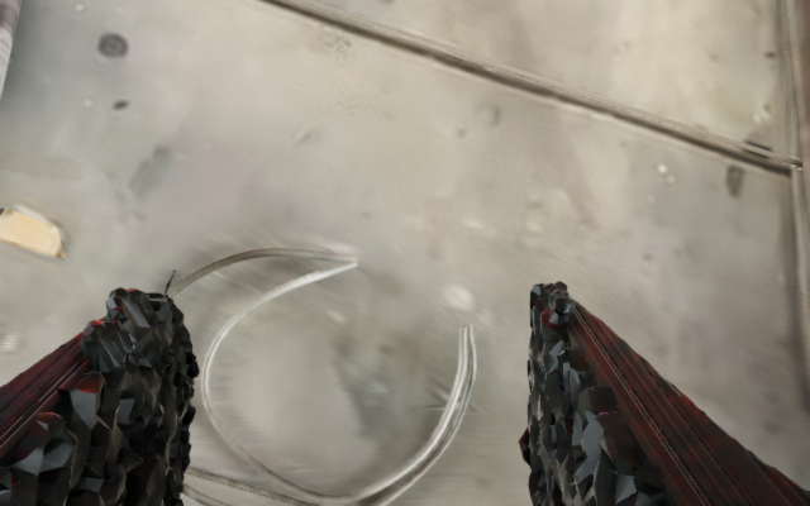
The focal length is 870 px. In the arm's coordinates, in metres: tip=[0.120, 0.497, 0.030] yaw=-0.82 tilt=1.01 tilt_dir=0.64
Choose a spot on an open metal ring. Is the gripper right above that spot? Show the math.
Open metal ring: at (382, 483)
Where the gripper would land: (295, 465)
Error right in the picture ≈ 0.020 m
Error up in the picture ≈ -0.005 m
Picture right, in the arm's axes = (cos(yaw), sin(yaw)) = (cos(-0.82), sin(-0.82)) = (0.682, -0.731)
Picture up, in the arm's axes = (-sin(yaw), cos(yaw)) = (0.731, 0.682)
Move = error right × picture right + error up × picture up = 0.020 × (0.682, -0.731) + (-0.005) × (0.731, 0.682) = (0.010, -0.018) m
Target = tip + move = (0.120, 0.497) + (0.010, -0.018) = (0.130, 0.479) m
Length of the move = √(0.010² + (-0.018)²) = 0.021 m
Lined up (within 0.02 m)? 0.021 ≥ 0.02, so no
